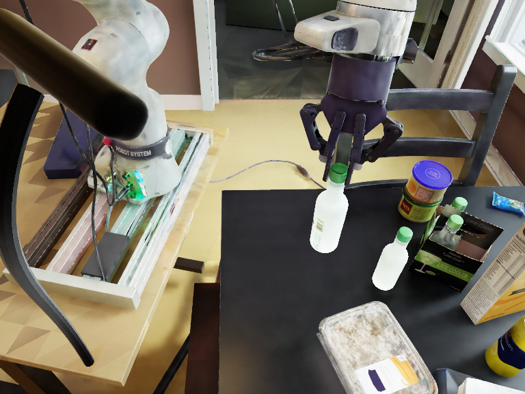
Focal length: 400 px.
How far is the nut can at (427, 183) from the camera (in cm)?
92.4
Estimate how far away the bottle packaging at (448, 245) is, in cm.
83.0
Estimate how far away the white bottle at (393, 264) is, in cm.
73.6
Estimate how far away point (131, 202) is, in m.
0.934
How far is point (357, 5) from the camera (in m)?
0.427
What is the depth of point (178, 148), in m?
1.130
